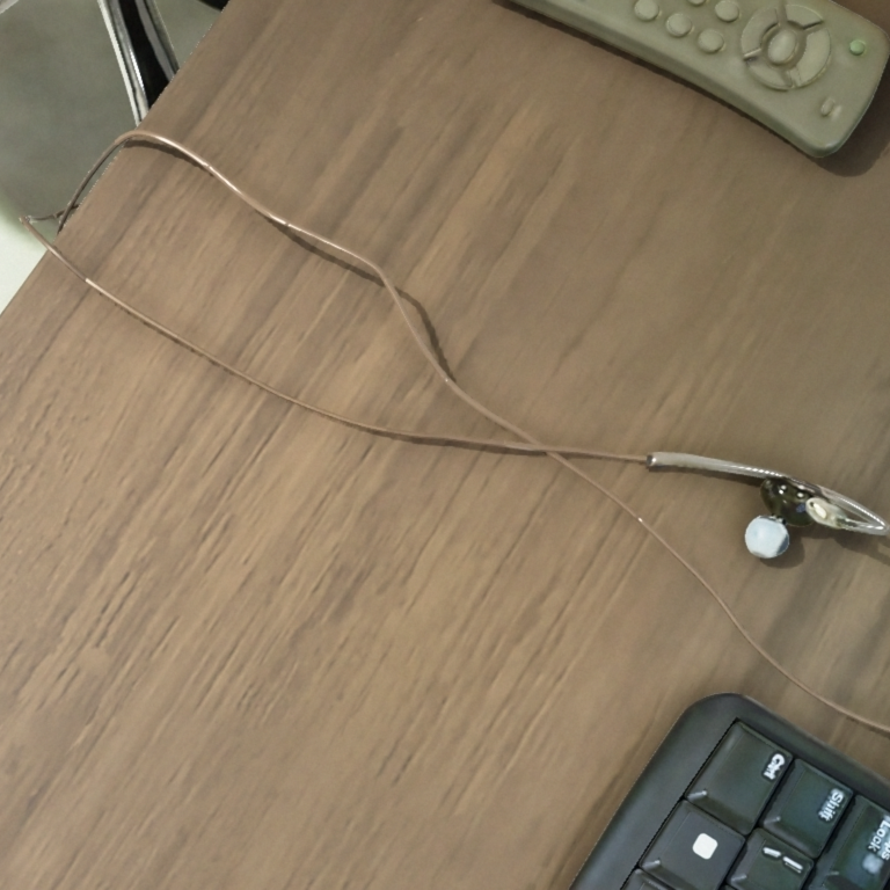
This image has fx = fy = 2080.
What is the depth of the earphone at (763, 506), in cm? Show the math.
Physical size ≈ 2.6 cm
Edges: (749, 550), (776, 470)
Size in pixels = √((776 - 749)² + (550 - 470)²) = 84 px
Depth = focal length · physical size / size in pixels = 2080 · 2.6 / 84 = 64.4 cm
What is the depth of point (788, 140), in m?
0.68
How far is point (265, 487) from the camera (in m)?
0.64
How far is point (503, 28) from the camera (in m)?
0.70
